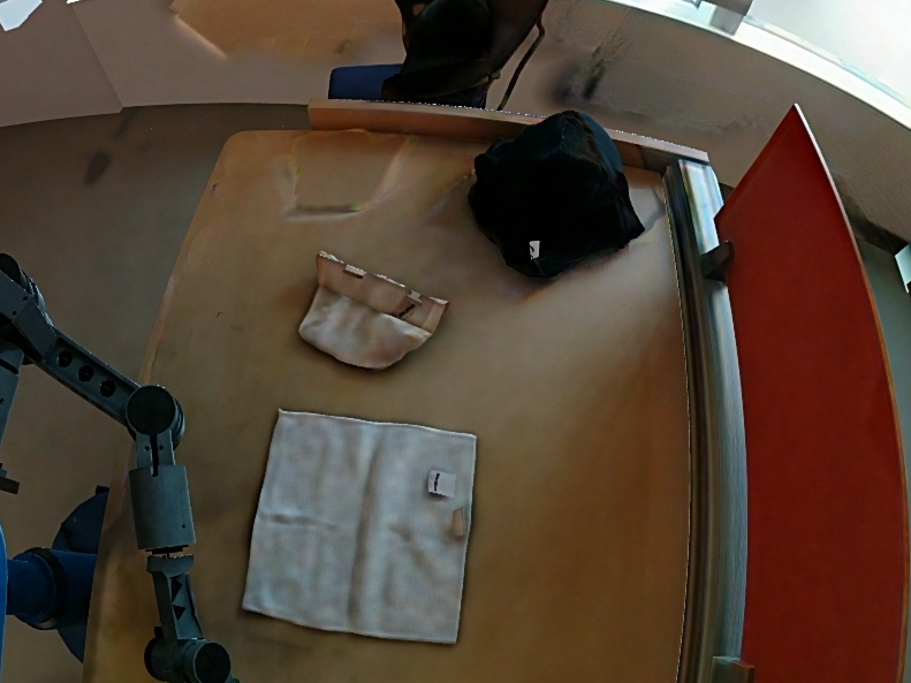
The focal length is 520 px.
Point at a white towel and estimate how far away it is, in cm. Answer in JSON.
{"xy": [379, 554], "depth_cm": 69.9}
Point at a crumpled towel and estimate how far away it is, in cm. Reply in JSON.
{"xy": [339, 325], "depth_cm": 80.6}
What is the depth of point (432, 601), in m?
0.682
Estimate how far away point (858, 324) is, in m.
0.438
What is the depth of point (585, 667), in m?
0.649
